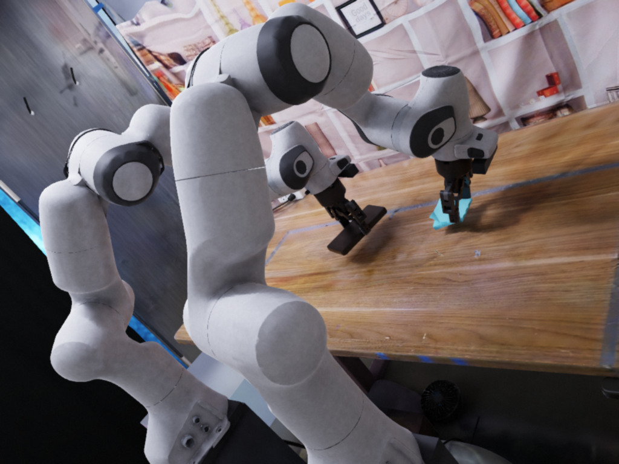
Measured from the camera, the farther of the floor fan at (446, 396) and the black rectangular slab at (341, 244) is the floor fan.
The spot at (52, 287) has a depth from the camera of 2.4m.
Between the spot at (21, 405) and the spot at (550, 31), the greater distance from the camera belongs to the spot at (21, 405).
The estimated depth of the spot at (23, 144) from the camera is 2.5m.
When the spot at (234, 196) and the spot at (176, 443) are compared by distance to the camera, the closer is the spot at (234, 196).
